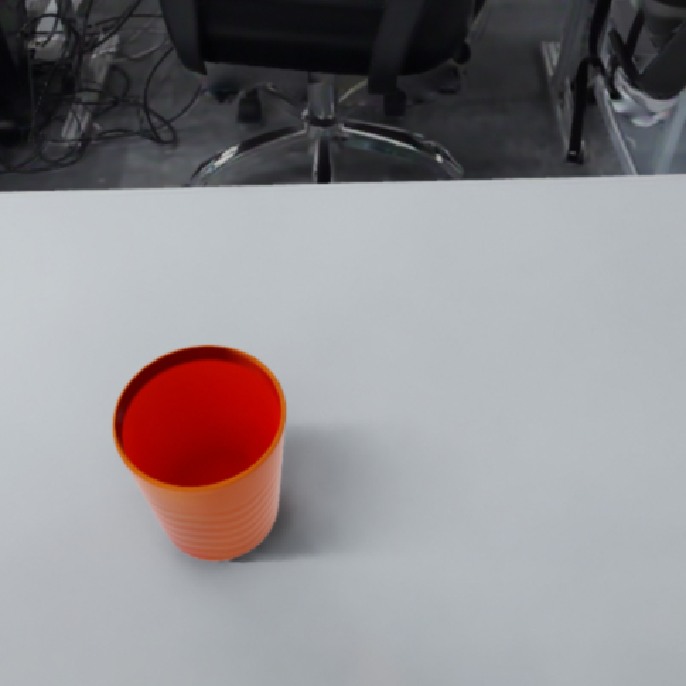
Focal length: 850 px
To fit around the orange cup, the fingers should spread 0.064 m.
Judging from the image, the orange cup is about 0.092 m long.
